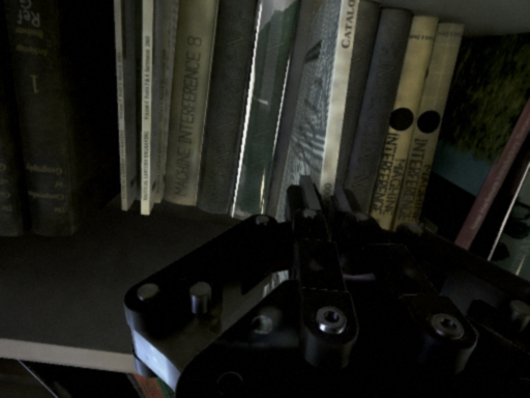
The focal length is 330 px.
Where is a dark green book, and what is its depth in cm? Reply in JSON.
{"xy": [271, 79], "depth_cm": 34.9}
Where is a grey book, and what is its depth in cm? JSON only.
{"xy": [367, 146], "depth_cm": 38.1}
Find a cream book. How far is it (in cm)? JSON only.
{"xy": [419, 144], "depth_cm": 37.7}
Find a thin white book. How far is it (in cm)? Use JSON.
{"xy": [328, 76], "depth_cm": 13.7}
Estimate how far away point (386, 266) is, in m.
0.093
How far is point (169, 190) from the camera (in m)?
0.406
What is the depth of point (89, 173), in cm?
38.3
